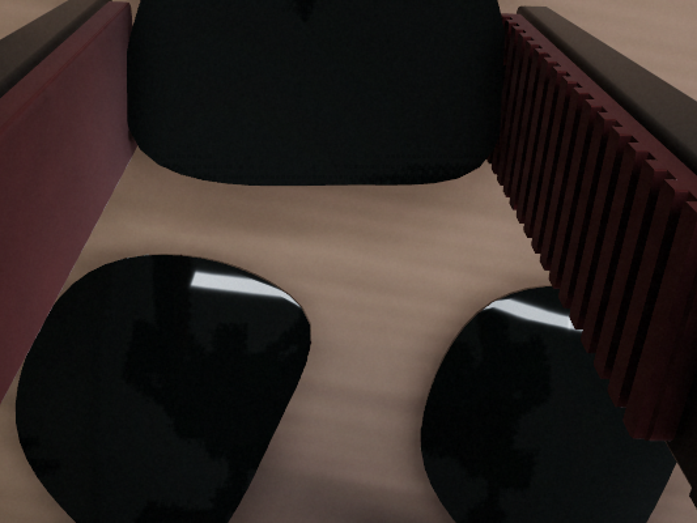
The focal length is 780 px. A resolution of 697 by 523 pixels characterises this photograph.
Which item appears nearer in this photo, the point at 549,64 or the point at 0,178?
the point at 0,178

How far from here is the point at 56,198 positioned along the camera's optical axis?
0.266ft

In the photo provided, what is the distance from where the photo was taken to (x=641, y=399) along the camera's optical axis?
0.066 metres

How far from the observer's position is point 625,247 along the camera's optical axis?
6.9 cm

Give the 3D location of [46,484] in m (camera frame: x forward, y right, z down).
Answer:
(0.137, -0.053, 0.039)

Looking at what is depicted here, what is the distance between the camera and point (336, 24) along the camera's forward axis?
115mm

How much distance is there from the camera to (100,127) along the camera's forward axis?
98mm

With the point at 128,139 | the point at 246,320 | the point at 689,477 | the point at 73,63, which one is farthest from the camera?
the point at 246,320

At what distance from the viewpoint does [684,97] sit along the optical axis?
0.259 feet

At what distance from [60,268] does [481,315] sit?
0.265ft

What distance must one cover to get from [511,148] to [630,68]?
23 mm

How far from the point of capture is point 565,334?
0.462 ft

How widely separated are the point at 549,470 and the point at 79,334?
0.086 metres

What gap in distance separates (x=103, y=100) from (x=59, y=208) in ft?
0.076

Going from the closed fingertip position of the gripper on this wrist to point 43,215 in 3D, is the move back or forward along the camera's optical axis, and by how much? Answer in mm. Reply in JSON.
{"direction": "back", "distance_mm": 45}

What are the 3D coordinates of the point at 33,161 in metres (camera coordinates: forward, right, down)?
(0.074, -0.030, -0.010)

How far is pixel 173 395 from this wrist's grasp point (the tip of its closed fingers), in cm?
6.0

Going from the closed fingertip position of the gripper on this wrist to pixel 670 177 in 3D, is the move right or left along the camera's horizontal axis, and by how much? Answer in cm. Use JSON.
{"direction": "right", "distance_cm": 3.1}

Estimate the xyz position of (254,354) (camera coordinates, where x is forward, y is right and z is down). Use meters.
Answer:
(0.137, -0.017, 0.016)

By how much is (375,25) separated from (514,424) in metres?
0.073

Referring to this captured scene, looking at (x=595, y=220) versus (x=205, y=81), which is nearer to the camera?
(x=595, y=220)

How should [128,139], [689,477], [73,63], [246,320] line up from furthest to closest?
[246,320]
[128,139]
[73,63]
[689,477]

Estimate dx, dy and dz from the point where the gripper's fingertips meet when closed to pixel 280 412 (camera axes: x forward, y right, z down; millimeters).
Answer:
(16, -7, 56)

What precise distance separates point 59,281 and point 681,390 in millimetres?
61

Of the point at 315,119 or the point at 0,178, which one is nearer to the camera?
the point at 0,178

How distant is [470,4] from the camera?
112mm

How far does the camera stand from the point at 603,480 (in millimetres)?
140
